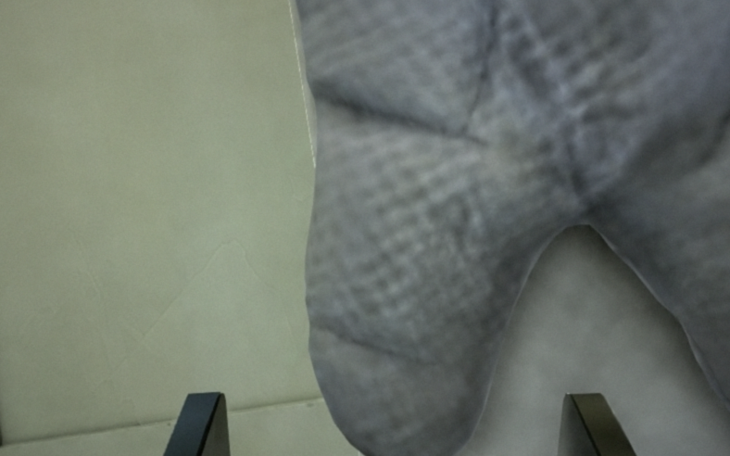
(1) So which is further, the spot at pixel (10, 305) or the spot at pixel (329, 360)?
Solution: The spot at pixel (10, 305)
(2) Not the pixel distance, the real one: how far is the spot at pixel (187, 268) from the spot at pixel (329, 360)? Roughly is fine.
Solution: Approximately 48 cm
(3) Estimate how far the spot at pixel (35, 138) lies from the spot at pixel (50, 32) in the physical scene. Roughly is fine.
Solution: Approximately 9 cm
